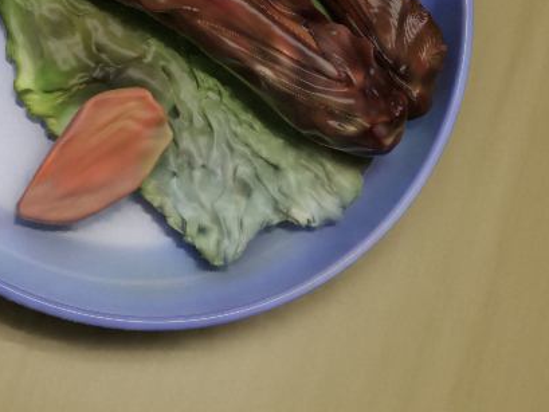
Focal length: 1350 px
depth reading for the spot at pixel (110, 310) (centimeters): 40
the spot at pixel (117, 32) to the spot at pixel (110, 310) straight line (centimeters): 9
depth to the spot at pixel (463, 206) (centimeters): 47
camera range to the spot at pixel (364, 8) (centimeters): 43
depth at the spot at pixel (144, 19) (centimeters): 43
